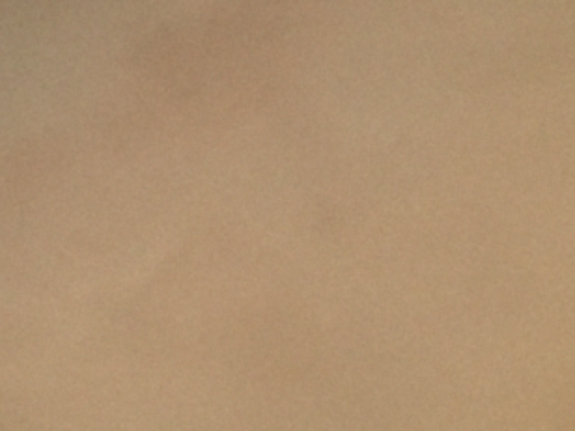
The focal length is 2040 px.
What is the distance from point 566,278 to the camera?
255 mm

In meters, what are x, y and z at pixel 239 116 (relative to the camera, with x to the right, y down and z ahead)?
(-0.005, -0.011, 0.240)

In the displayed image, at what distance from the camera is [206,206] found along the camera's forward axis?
24.7 cm

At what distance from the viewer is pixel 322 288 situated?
25.5cm

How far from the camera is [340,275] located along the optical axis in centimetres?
25.4

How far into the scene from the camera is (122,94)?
23.8 cm

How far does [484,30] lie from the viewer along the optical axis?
0.233 metres

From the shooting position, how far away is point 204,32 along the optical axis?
0.764ft

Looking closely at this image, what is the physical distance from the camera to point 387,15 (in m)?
0.232

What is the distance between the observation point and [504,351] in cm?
26.1
